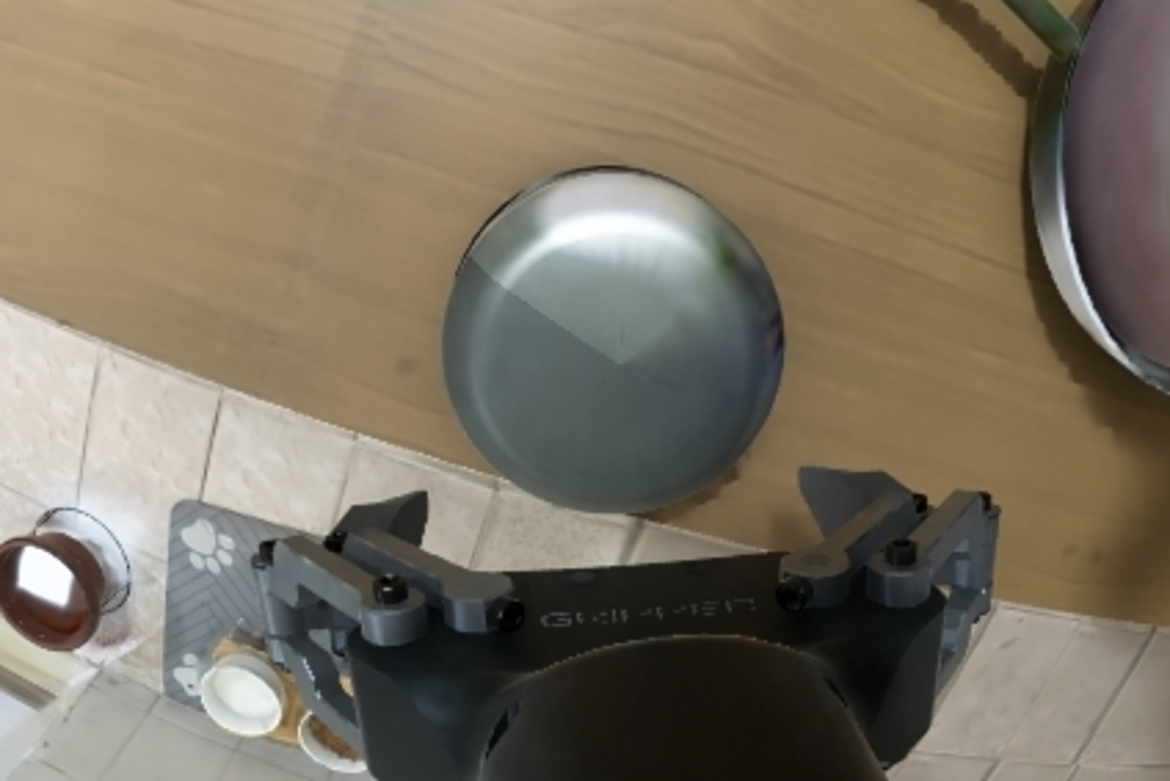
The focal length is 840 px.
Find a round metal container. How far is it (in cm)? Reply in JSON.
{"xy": [666, 346], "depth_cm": 25.8}
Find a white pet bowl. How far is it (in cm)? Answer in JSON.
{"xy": [235, 696], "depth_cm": 108.3}
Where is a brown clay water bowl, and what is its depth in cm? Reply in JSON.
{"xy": [56, 591], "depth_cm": 104.6}
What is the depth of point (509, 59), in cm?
30.7
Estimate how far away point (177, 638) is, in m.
1.164
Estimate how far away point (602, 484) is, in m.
0.264
